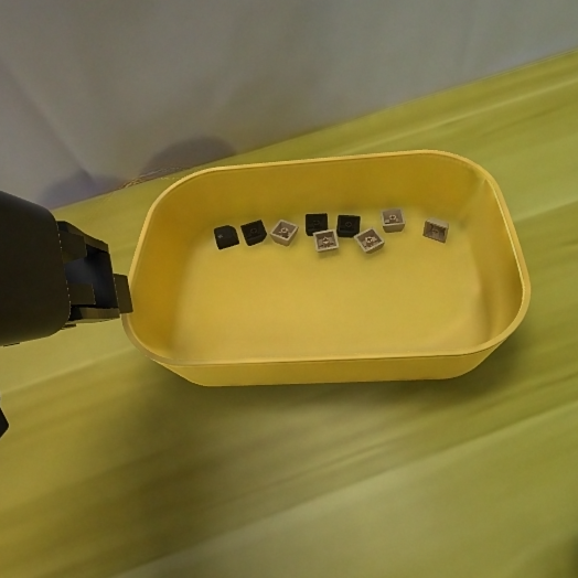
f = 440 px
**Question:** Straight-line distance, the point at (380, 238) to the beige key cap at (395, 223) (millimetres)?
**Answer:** About 19 millimeters.

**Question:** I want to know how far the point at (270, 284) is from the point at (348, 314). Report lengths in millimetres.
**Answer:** About 65 millimeters.

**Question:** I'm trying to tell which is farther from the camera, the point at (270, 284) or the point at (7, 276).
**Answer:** The point at (270, 284).

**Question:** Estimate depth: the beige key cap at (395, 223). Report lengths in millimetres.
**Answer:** About 340 millimeters.

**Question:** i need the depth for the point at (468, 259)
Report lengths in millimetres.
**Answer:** About 319 millimeters.

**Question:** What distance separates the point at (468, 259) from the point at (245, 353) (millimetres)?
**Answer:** About 175 millimeters.

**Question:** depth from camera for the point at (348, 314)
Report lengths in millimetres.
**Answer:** About 316 millimeters.

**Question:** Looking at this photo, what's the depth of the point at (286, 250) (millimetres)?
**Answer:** About 355 millimeters.

